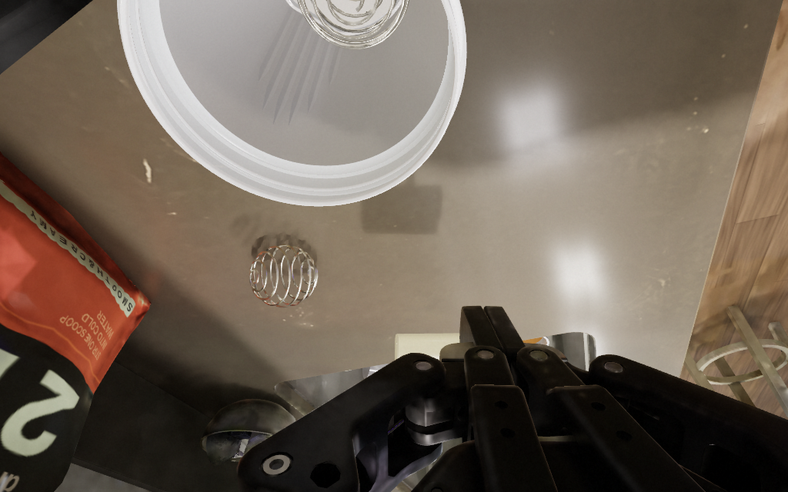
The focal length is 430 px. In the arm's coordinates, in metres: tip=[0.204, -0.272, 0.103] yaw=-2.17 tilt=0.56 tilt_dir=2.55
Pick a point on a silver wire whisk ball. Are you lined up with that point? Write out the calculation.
Silver wire whisk ball: at (292, 270)
Spot straight below the gripper: (448, 126)
Gap right in the picture: about -0.122 m
Gap up in the picture: about -0.135 m
Picture right, in the arm's axes = (cos(yaw), sin(yaw)) = (cos(-2.17), sin(-2.17)) = (-0.564, -0.826)
Picture up, in the arm's axes = (-sin(yaw), cos(yaw)) = (0.826, -0.564)
Move = gap right * picture right + gap up * picture up = -0.122 * (-0.564, -0.826) + (-0.135) * (0.826, -0.564) = (-0.043, 0.177) m
New position = tip + move = (0.204, -0.272) + (-0.043, 0.177) = (0.161, -0.095) m
Distance to move = sqrt((-0.043)^2 + 0.177^2) = 0.182 m
Lined up (within 0.02 m)? 0.182 >= 0.02, so no
